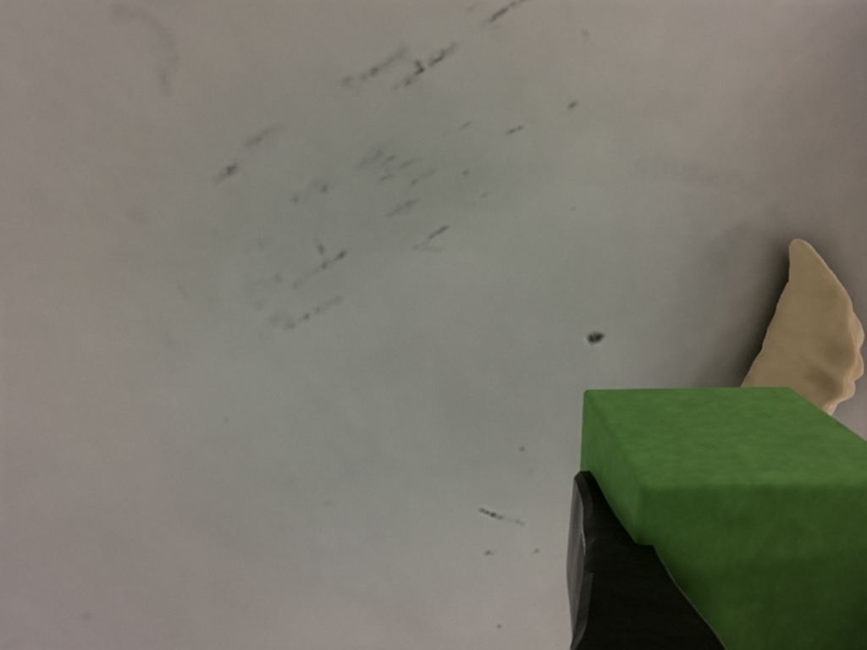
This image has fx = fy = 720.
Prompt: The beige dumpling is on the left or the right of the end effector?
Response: right

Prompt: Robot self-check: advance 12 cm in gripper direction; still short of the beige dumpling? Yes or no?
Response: no

